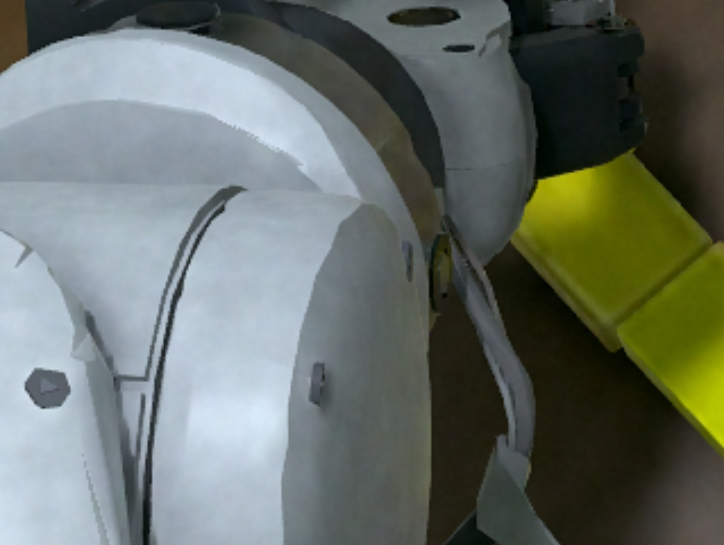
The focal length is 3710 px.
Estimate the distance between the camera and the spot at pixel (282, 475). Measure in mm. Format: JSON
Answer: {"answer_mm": 446}
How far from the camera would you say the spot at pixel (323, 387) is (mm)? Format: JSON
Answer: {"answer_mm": 453}
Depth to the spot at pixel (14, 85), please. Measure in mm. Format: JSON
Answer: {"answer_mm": 543}
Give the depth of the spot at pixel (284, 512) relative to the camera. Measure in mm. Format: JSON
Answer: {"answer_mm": 446}
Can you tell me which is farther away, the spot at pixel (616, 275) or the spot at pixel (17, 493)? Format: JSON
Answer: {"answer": "spot at pixel (616, 275)"}
